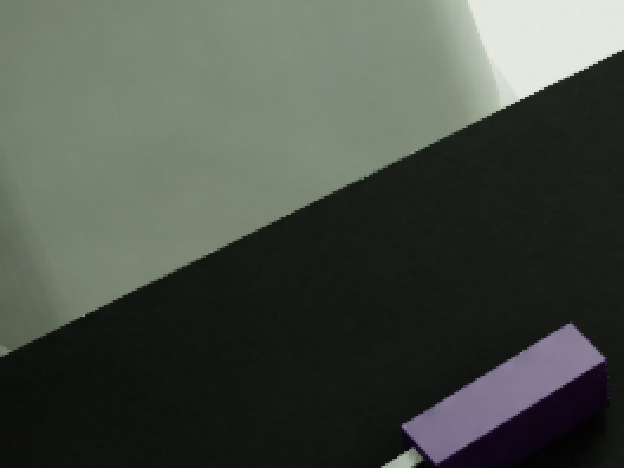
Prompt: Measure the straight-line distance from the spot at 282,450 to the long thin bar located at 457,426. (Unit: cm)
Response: Roughly 3.9 centimetres

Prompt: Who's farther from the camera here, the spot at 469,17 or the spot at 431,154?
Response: The spot at 469,17

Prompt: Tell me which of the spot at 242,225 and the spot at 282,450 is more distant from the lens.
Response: The spot at 242,225

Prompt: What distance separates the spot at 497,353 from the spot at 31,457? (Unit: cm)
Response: Roughly 9.5 centimetres

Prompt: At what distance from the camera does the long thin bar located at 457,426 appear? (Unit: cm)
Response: Roughly 79.9 centimetres

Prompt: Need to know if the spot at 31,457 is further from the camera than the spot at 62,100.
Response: No

